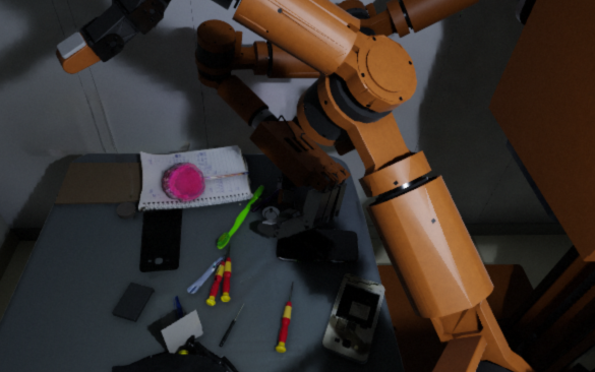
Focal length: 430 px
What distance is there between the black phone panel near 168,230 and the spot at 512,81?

About 629 mm.

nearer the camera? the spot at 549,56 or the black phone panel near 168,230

The spot at 549,56.

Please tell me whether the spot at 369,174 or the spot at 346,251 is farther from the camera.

The spot at 346,251.

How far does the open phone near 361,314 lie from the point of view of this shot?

About 703 mm.

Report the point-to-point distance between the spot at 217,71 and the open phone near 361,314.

About 488 mm.

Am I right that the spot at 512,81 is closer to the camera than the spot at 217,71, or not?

Yep.

